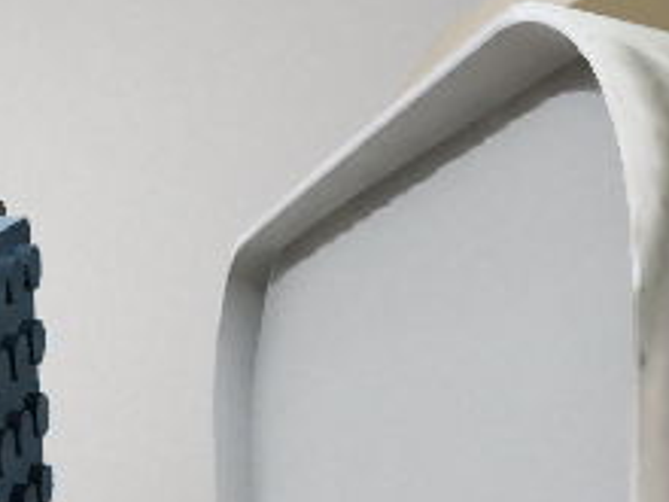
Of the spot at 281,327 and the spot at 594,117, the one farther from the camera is the spot at 281,327.
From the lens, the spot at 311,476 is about 27.6 centimetres away.
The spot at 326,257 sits 27.5 centimetres from the camera.
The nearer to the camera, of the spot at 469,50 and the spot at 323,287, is the spot at 469,50.
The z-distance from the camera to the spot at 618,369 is 16.2 centimetres.
